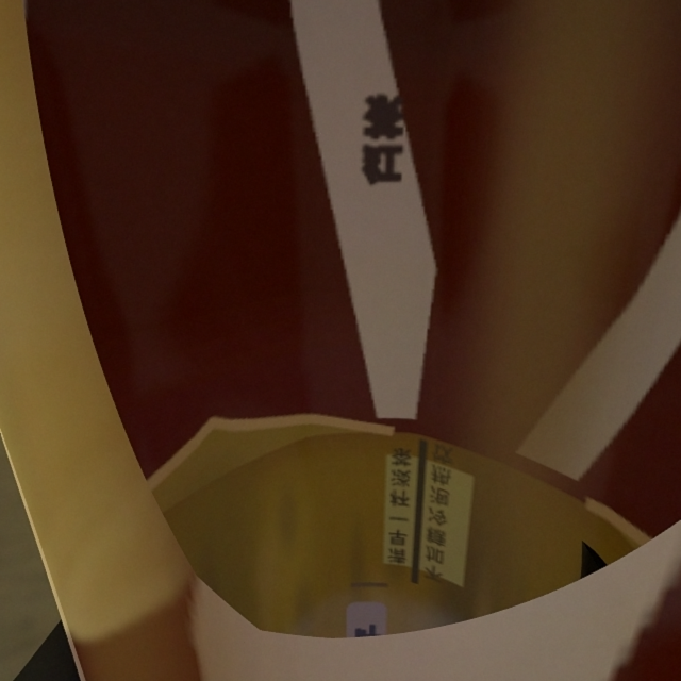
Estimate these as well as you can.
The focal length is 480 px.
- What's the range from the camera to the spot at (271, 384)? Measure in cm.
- The camera is 8.0 centimeters from the spot at (271, 384).
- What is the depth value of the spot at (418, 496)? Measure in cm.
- 9.3 centimeters, roughly.
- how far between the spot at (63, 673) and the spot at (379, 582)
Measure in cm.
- Around 6.3 centimeters.
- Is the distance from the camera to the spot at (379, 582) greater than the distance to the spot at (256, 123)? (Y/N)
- Y
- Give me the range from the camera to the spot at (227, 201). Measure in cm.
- Somewhere near 6.6 centimeters.
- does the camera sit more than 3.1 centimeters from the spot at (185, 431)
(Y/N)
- Y
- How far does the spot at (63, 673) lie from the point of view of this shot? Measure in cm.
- About 5.4 centimeters from the camera.
